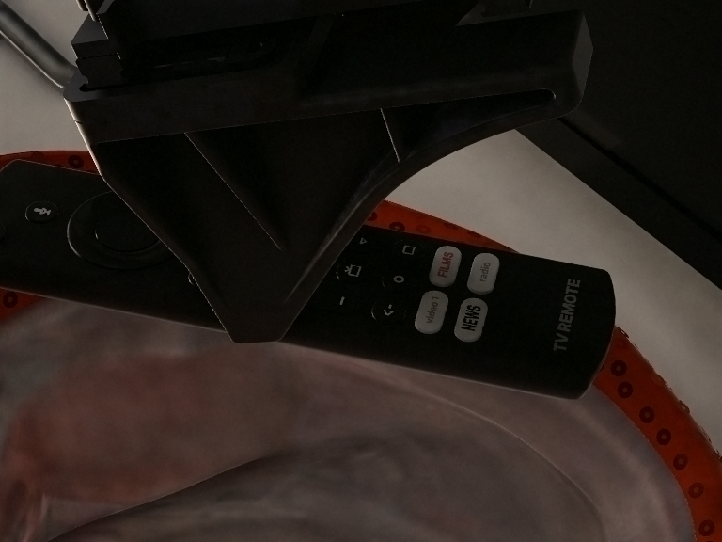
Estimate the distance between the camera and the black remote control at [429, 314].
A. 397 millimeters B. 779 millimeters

A.

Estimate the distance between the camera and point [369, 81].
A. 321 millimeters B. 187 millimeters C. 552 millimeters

A.

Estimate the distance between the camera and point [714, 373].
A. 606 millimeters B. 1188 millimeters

A.

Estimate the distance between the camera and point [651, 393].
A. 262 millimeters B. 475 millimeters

B.

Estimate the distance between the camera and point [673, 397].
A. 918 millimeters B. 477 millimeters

B.

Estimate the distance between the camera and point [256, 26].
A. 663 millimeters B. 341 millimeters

B.

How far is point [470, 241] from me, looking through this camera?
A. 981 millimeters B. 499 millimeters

B.

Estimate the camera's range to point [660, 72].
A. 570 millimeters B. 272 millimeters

A.

